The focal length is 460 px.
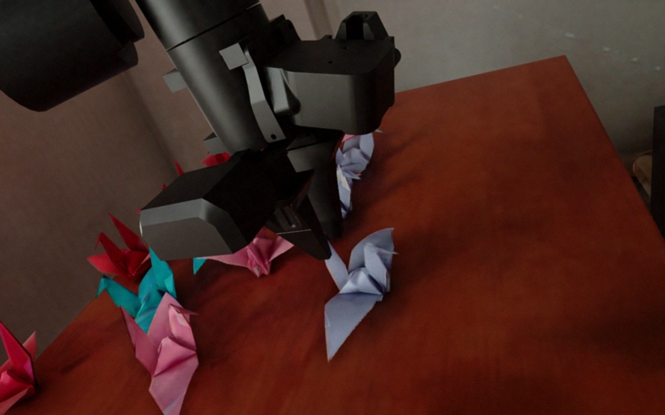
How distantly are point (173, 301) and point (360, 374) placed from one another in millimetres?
165

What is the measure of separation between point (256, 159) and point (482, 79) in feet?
1.561

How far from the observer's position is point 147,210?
0.710ft

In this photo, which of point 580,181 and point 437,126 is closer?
point 580,181

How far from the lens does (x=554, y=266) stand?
300 millimetres

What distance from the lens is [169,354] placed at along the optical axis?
316mm

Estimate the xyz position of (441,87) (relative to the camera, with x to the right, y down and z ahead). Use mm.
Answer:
(156, -171, 654)

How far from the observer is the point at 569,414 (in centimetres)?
21.8

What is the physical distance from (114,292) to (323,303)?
0.178m

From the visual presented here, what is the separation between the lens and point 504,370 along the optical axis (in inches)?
9.76

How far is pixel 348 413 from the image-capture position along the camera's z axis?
0.837 ft

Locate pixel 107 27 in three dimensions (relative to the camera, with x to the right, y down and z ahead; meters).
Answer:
(-0.105, -0.084, 0.214)

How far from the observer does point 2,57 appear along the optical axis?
210 mm

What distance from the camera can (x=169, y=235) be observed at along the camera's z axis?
0.213m

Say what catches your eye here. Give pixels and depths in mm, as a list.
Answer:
- red origami crane (123, 262): 448 mm
- light blue origami crane (362, 298): 308 mm
- pink origami crane (177, 361): 318 mm

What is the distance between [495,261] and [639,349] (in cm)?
10.3

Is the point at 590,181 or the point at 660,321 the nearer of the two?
the point at 660,321
